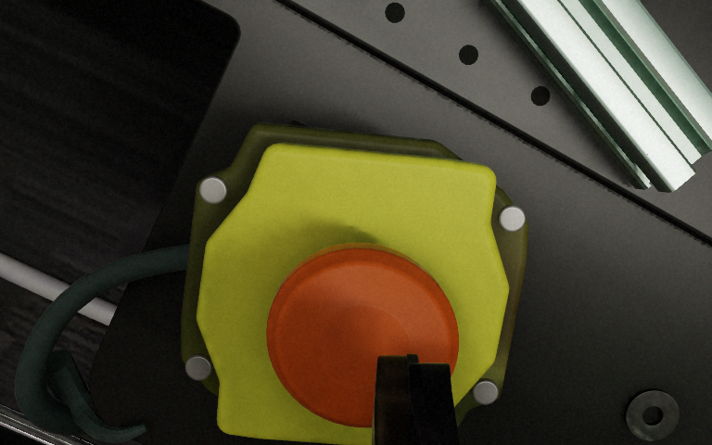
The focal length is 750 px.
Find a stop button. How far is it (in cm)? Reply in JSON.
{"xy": [291, 255], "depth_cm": 18.7}
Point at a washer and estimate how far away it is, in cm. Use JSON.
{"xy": [647, 400], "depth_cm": 25.9}
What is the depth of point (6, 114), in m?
1.065
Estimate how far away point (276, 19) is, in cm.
23.5
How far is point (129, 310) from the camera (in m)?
0.251
